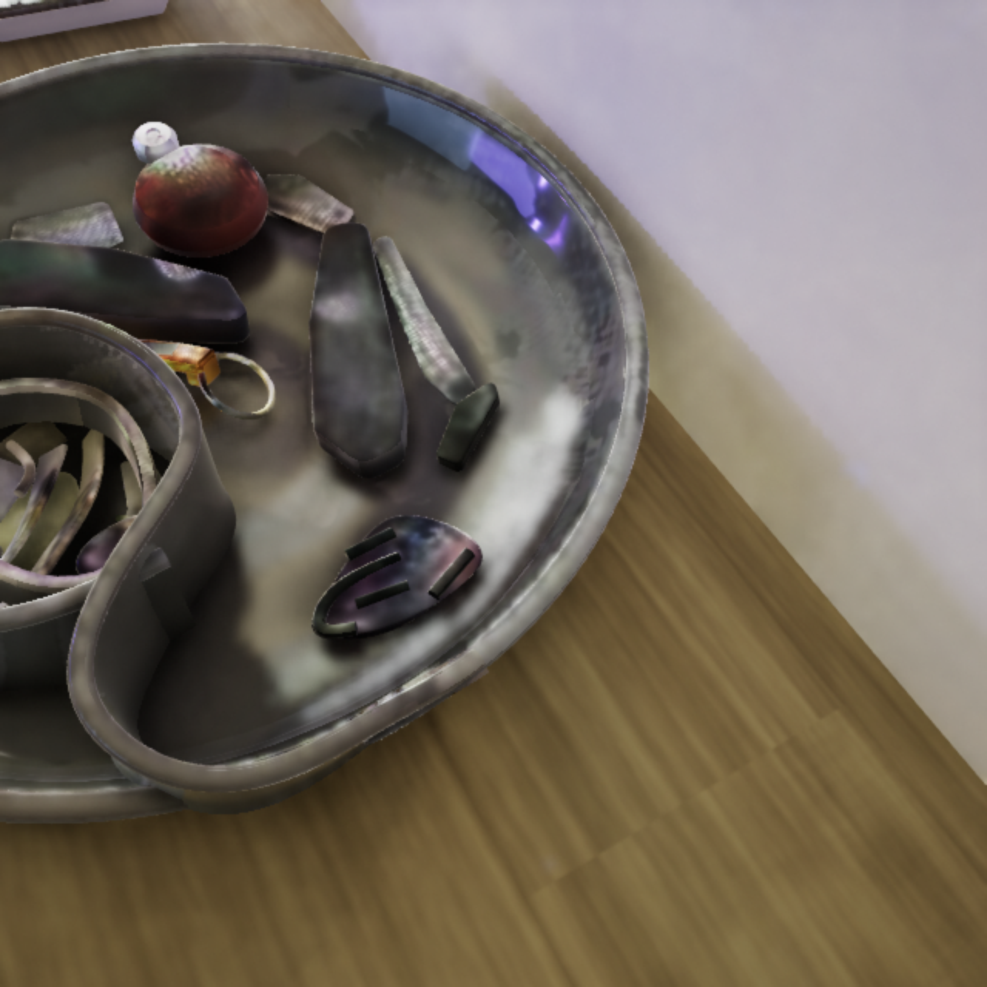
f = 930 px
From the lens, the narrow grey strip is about 30cm away.
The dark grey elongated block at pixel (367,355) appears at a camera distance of 30cm.
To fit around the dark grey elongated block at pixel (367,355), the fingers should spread 3cm.
